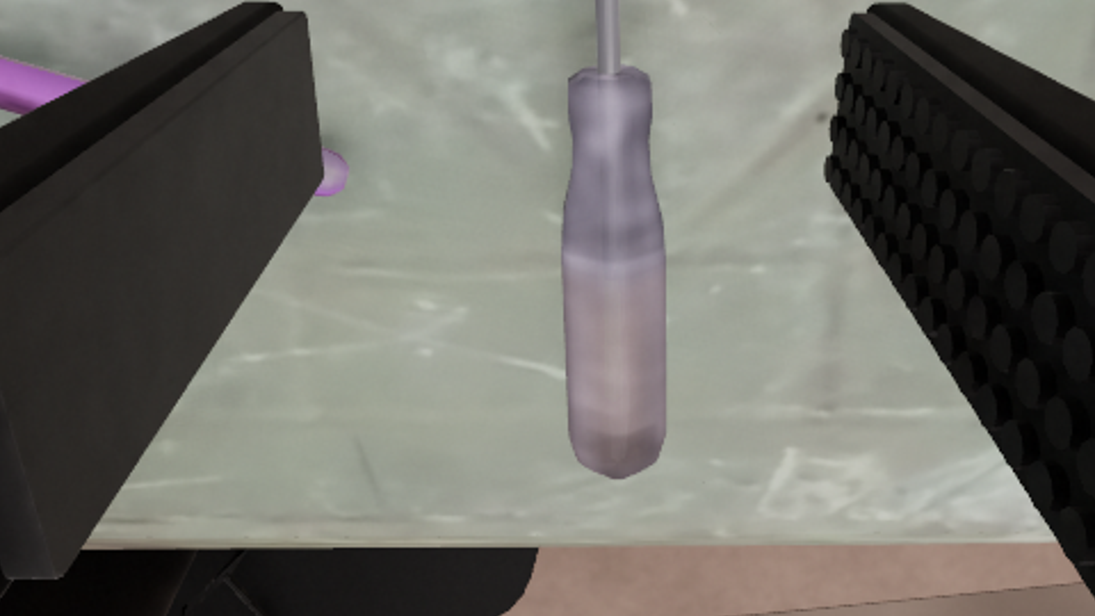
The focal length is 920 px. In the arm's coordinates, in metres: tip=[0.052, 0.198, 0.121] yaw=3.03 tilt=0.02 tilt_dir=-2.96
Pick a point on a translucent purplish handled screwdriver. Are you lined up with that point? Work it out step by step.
Translucent purplish handled screwdriver: at (612, 190)
Going straight down, the gripper lands at: (567, 5)
Error right in the picture: about 0.007 m
Error up in the picture: about -0.025 m
Picture right, in the arm's axes = (cos(yaw), sin(yaw)) = (cos(3.03), sin(3.03)) = (-0.994, 0.111)
Picture up, in the arm's axes = (-sin(yaw), cos(yaw)) = (-0.111, -0.994)
Move = error right * picture right + error up * picture up = 0.007 * (-0.994, 0.111) + (-0.025) * (-0.111, -0.994) = (-0.004, 0.026) m
Goal = tip + move = (0.052, 0.198) + (-0.004, 0.026) = (0.048, 0.224) m
Length of the move = sqrt((-0.004)^2 + 0.026^2) = 0.026 m
Lined up (within 0.02 m)? 0.026 >= 0.02, so no
